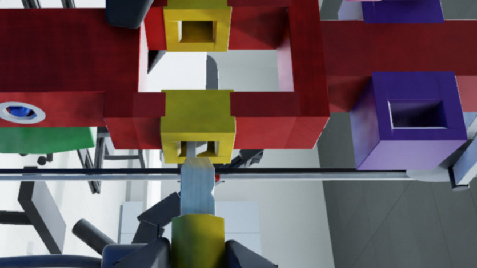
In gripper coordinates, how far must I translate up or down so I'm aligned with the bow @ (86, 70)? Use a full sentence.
In the gripper's own frame, the vertical correction needed to align with the bow @ (86, 70) is 61 millimeters up.

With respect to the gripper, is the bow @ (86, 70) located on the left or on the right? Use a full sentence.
From the hand's current position, the bow @ (86, 70) is to the left.

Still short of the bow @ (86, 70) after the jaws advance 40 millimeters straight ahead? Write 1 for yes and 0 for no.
0

